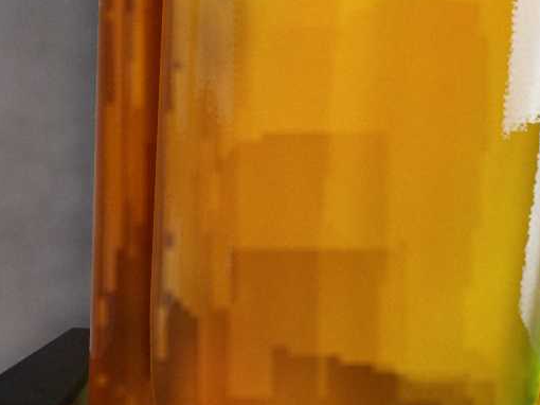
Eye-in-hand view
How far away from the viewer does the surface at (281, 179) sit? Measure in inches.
~2.8 in.
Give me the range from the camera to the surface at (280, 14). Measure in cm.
~6.9 cm.
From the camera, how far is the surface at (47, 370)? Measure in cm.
~9.1 cm.
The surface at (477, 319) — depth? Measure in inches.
~3.0 in.
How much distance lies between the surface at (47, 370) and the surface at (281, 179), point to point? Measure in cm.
~3.4 cm.
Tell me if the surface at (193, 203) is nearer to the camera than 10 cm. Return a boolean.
True
